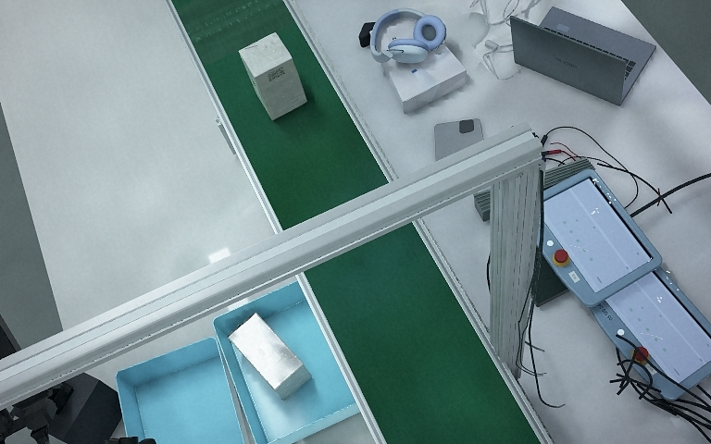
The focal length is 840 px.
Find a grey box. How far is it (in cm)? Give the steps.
Location: (279, 366)
Edge pixels: (241, 323), (298, 388)
Size in pixels = √((298 − 241)² + (388 − 323)²) = 86 px
Actual size ≈ 19.0 cm
Depth = focal length × actual size ÷ size in pixels = 840 × 19.0 ÷ 86 = 185.6 cm
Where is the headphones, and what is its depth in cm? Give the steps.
Location: (422, 42)
Edge pixels: (371, 35), (446, 35)
Size in pixels = 446 − 371 = 75 px
Actual size ≈ 20.6 cm
Depth = focal length × actual size ÷ size in pixels = 840 × 20.6 ÷ 75 = 230.7 cm
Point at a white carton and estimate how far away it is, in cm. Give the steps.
Location: (433, 76)
Edge pixels: (392, 88), (456, 57)
Size in pixels = √((456 − 392)² + (88 − 57)²) = 71 px
Actual size ≈ 18.9 cm
Depth = focal length × actual size ÷ size in pixels = 840 × 18.9 ÷ 71 = 223.6 cm
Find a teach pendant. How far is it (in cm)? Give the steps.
Location: (573, 210)
Edge pixels: (549, 188), (625, 287)
Size in pixels = √((625 − 549)² + (287 − 188)²) = 125 px
Actual size ≈ 29.8 cm
Depth = focal length × actual size ÷ size in pixels = 840 × 29.8 ÷ 125 = 200.3 cm
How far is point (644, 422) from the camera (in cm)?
181.4
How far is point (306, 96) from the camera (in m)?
2.006
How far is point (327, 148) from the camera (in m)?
1.930
